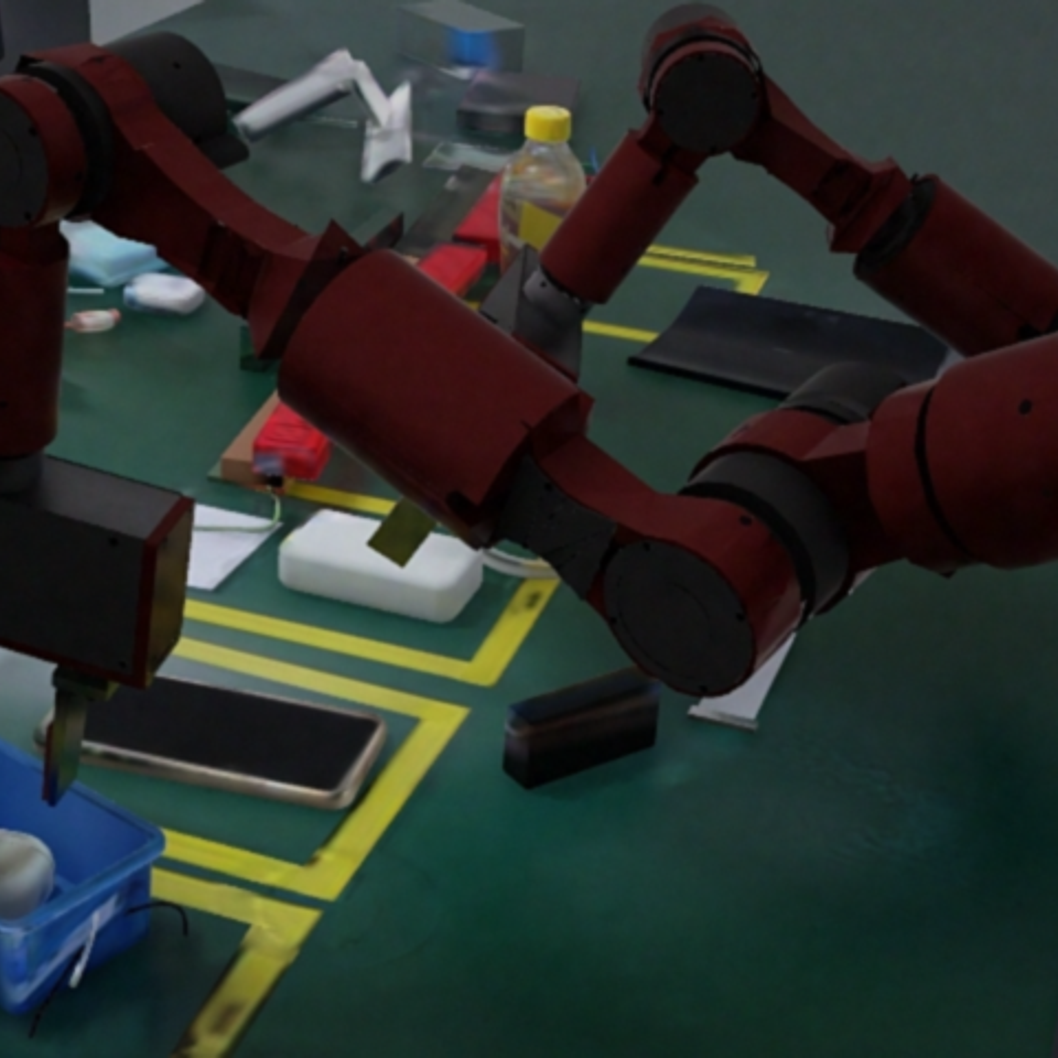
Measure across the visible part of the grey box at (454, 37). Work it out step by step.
Actual size ≈ 16.2 cm
Endpoints: (396, 16), (522, 63)
Size in pixels = √((522 − 396)² + (63 − 16)²) = 134 px
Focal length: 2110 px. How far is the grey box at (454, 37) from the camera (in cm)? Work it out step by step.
Distance = focal length × actual size ÷ size in pixels = 2110 × 16.2 ÷ 134 = 255.1 cm
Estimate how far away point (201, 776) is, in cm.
110.2
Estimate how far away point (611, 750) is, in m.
1.141
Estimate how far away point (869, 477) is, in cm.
71.5
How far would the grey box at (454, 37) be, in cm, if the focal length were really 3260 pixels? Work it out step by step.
Distance = focal length × actual size ÷ size in pixels = 3260 × 16.2 ÷ 134 = 394.1 cm
